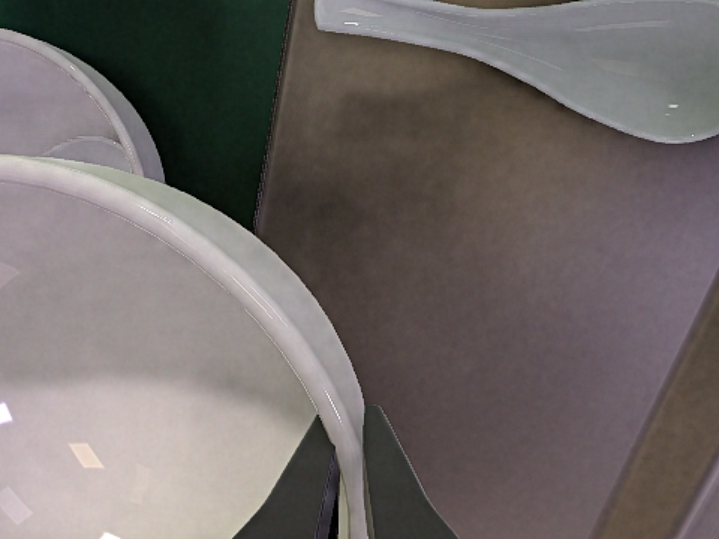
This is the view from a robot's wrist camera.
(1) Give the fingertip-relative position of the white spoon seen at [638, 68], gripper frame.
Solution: Head 84 millimeters to the right, 46 millimeters up and 95 millimeters forward.
